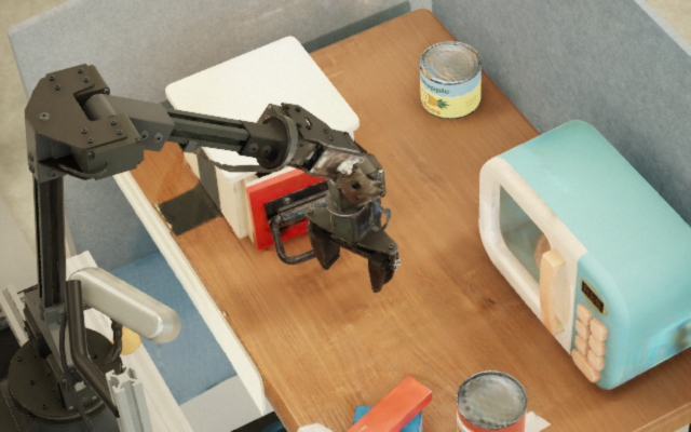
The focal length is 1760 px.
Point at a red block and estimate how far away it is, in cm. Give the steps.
Position in the image: (389, 409)
Endpoints: (380, 401), (403, 427)
Size in the image = √((403 − 380)² + (427 − 401)²) = 35 px
Physical size ≈ 3.1 cm
Distance = focal length × physical size ÷ size in the image = 1760 × 3.1 ÷ 35 = 155.9 cm
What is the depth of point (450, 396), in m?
1.614
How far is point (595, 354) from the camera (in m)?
1.568
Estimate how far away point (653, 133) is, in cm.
161.1
